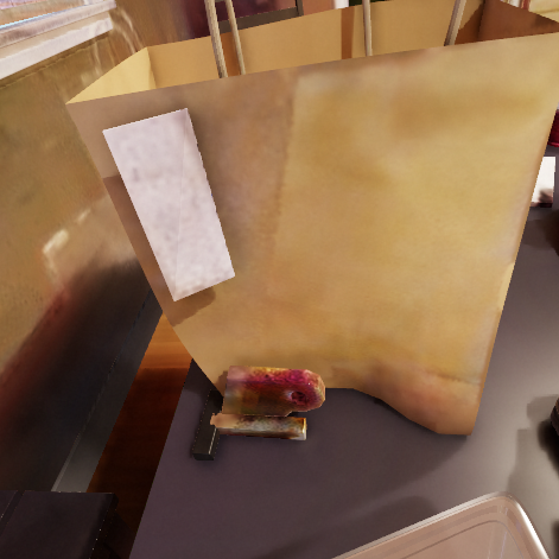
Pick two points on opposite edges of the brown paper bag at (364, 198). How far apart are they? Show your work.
Real size ≈ 23.2 cm
Edge pixels: (89, 151), (524, 226)
Size in pixels = sqrt((524 - 89)^2 + (226 - 151)^2) = 441 px
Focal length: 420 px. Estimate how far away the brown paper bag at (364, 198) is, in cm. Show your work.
Depth = focal length * real size / size in pixels = 420 * 23.2 / 441 = 22.1 cm
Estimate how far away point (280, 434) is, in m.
0.338
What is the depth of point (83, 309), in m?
1.192
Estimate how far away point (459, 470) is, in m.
0.303
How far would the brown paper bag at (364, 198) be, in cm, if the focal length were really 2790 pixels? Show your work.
Depth = focal length * real size / size in pixels = 2790 * 23.2 / 441 = 146.8 cm
